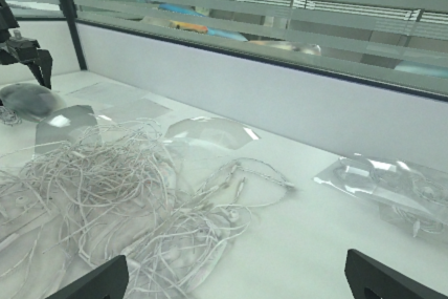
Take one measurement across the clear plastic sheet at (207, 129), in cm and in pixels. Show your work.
Physical span ≈ 16.2 cm
Edge pixels: (172, 124), (257, 138)
Span in pixels = sqrt((257 - 172)^2 + (138 - 124)^2) = 86 px
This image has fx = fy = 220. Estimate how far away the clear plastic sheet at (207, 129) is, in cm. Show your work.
Depth = focal length * physical span / span in pixels = 220 * 16.2 / 86 = 41.4 cm
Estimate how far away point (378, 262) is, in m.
0.08
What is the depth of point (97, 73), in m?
0.64
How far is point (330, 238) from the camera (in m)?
0.25
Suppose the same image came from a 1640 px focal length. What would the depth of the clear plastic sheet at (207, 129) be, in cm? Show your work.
Depth = focal length * physical span / span in pixels = 1640 * 16.2 / 86 = 308.9 cm
